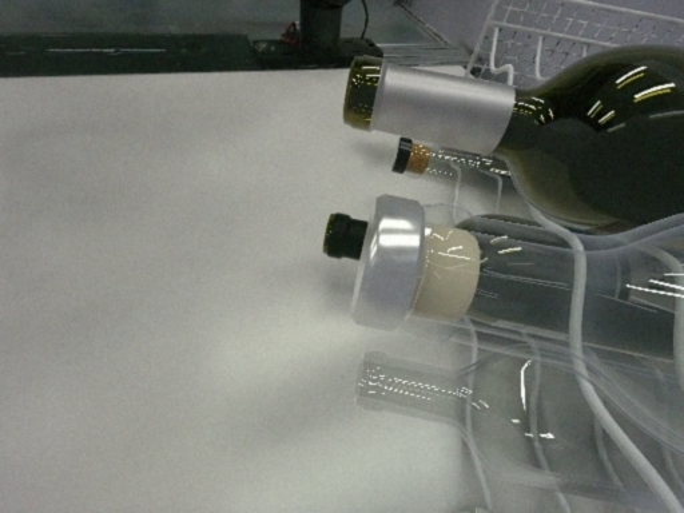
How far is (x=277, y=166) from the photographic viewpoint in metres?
0.33

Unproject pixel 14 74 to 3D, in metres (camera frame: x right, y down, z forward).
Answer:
(-0.396, -0.220, 0.383)

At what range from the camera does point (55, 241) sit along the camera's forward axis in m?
0.25

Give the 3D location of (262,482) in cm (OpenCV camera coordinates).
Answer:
(-4.3, 12.2, 17.2)

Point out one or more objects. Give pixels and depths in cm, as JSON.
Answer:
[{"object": "white wine rack", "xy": [664, 20], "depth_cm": 27.4}]

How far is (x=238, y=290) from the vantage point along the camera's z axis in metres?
0.24

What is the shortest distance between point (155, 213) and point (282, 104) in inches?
8.76

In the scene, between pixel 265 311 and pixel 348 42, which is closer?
pixel 265 311

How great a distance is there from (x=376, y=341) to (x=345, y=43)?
1.665 ft

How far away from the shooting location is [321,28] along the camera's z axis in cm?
45.7

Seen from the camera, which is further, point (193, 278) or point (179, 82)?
point (179, 82)

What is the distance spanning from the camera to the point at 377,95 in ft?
0.42

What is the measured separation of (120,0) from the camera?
558mm

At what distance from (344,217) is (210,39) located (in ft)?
1.55

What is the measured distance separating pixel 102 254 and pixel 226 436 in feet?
0.56

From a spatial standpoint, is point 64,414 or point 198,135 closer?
point 64,414

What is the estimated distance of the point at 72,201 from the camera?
27.5cm

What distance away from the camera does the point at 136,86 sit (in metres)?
0.40
